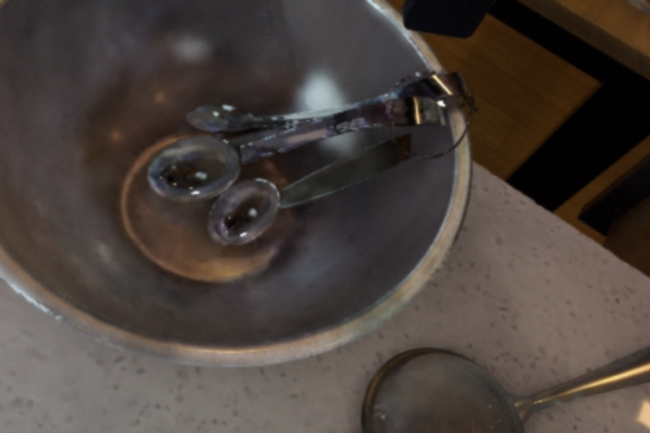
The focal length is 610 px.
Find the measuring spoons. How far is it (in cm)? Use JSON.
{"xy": [209, 171], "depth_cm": 29.4}
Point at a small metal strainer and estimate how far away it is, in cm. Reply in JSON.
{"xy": [449, 422], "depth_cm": 24.9}
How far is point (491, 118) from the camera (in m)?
1.636
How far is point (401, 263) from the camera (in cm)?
24.2
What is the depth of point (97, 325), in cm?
18.2
